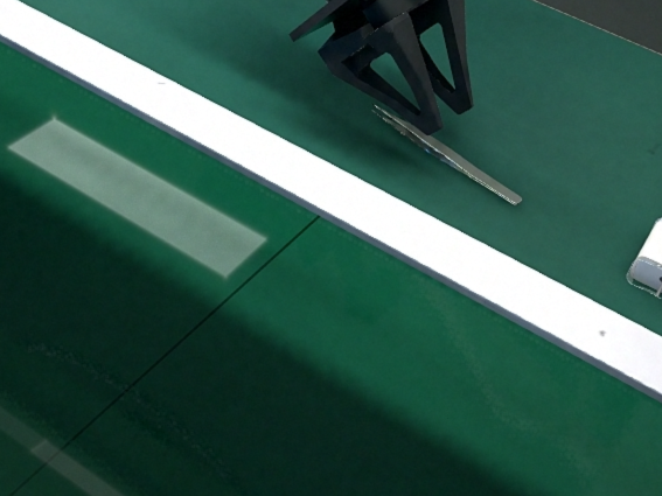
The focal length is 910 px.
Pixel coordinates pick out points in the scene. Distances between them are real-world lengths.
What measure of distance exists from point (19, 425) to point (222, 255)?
0.485 feet

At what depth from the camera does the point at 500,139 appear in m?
0.631

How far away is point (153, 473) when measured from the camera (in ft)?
1.395

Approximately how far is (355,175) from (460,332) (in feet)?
0.438

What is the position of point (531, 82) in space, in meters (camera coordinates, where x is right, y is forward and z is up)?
(0.152, 0.686, 0.125)

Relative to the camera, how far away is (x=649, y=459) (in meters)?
0.463

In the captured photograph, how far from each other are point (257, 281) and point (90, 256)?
0.094m

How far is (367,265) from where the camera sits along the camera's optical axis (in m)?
0.535

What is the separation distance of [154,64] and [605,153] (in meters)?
0.322

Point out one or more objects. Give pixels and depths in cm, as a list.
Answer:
- silver metal tweezers (438, 147): 60.4 cm

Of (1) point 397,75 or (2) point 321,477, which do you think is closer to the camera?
(2) point 321,477

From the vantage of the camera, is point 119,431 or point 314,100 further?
point 314,100

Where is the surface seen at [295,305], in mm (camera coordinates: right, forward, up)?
(-19, 507, -32)

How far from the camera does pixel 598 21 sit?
2.251 meters

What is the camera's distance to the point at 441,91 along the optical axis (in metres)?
0.608

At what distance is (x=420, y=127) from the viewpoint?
582 millimetres

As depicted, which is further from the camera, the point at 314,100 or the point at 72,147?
the point at 314,100

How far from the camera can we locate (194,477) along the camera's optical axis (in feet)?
1.397
